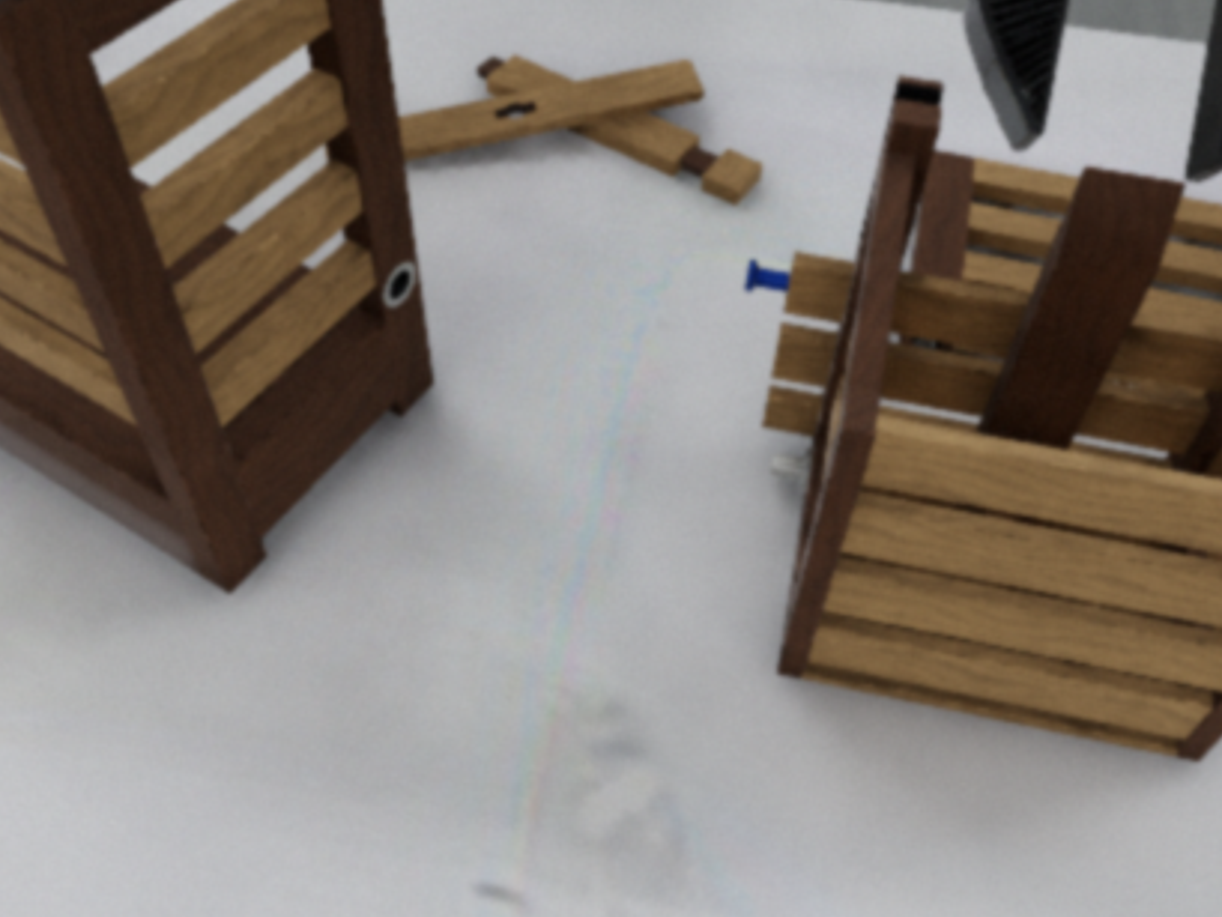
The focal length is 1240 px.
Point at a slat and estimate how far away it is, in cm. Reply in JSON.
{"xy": [652, 150], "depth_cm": 53.3}
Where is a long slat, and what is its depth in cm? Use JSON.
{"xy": [485, 123], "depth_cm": 53.5}
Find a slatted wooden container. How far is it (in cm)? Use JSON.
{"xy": [1139, 592], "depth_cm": 31.6}
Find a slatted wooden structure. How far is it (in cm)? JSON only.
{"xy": [156, 356], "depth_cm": 31.2}
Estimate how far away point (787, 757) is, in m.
0.368
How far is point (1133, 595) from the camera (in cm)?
31.8
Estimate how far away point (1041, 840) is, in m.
0.356
